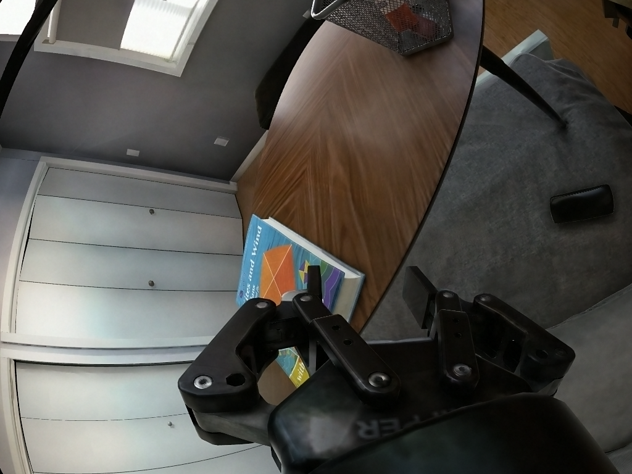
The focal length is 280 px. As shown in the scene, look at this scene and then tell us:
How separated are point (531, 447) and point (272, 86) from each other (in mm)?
1995

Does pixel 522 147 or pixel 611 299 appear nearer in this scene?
pixel 611 299

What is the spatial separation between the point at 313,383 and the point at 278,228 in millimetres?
345

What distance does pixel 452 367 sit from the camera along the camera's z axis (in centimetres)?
6.9

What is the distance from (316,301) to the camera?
0.12 metres

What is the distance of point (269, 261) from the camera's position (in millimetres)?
374

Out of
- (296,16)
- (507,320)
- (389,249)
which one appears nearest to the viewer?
(507,320)

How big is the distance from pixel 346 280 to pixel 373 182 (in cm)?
10.1

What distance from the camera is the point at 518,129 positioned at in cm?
53.5

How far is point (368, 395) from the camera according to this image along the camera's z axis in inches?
2.45

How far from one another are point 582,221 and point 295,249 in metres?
0.59

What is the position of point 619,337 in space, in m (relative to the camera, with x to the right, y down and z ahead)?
(0.462, 0.154, 0.229)

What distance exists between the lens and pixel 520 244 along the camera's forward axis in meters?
0.55

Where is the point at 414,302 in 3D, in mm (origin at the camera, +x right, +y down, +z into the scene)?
(55, 36, 147)

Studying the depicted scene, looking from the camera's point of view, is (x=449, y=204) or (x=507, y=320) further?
(x=449, y=204)

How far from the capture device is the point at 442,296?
120mm

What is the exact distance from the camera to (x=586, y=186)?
39.6 centimetres
